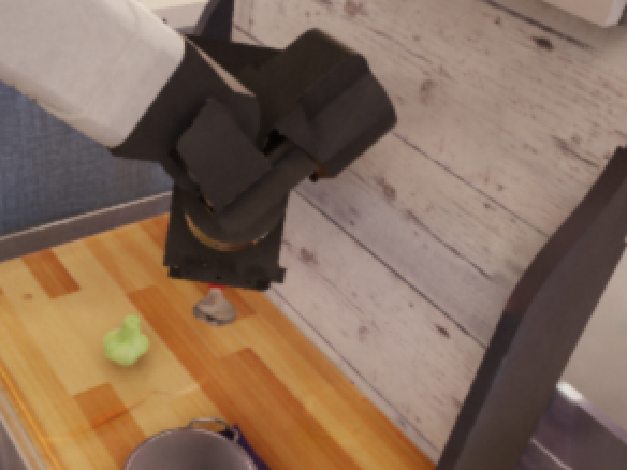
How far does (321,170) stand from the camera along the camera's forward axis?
1.433 feet

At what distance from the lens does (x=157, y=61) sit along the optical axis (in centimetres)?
32.4

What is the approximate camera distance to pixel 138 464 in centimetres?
48.4

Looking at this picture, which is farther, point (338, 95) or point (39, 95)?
point (338, 95)

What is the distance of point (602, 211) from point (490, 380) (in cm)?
11.1

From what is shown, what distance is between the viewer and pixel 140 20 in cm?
31.5

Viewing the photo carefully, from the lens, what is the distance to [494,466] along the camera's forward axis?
1.782 feet

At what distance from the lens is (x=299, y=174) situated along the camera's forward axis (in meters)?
0.418

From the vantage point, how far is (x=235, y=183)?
379 mm

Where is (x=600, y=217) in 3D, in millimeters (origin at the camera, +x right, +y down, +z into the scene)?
(140, -8, 413)

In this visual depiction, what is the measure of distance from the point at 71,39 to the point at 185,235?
8.76 inches

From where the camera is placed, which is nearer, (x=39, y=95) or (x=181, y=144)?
(x=39, y=95)

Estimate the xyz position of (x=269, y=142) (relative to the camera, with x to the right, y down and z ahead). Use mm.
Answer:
(-23, -47, 416)

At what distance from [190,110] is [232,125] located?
22 mm

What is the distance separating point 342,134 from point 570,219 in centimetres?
12.1

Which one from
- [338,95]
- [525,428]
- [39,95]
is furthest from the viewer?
[525,428]

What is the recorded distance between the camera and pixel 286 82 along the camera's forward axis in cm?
41.1
